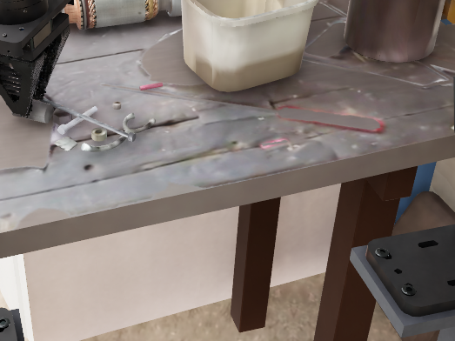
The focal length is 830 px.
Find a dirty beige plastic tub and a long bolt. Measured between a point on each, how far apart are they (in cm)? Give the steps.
Dirty beige plastic tub: pixel (254, 18), depth ≈ 76.2 cm
Long bolt: pixel (132, 136), depth ≈ 73.0 cm
Gap in the image plane ≈ 15.6 cm
Depth gap = 76.2 − 73.0 = 3.2 cm
Straight-line distance = √(gap in the image plane² + depth gap²) = √(15.6² + 3.2²) = 15.9 cm
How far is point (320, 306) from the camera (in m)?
1.09
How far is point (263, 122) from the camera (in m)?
0.77
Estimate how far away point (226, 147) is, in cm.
74.0
